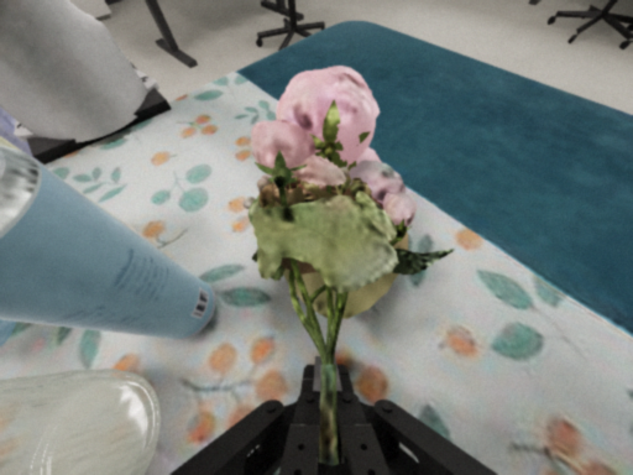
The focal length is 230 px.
does the pink flower bouquet seen at column 302, row 213 sit further than 6 centimetres away from the lens
A) No B) Yes
Answer: B
does point column 434, row 296 sit further than 30 centimetres away from the lens
A) Yes B) No
Answer: B
does point column 346, row 422 sit further than 4 centimetres away from the lens
A) Yes B) No
Answer: A
does point column 330, row 78 sit further than 20 centimetres away from the lens
A) No B) Yes
Answer: A
does point column 31, row 193 sit further than 5 centimetres away from the lens
A) Yes B) No
Answer: A
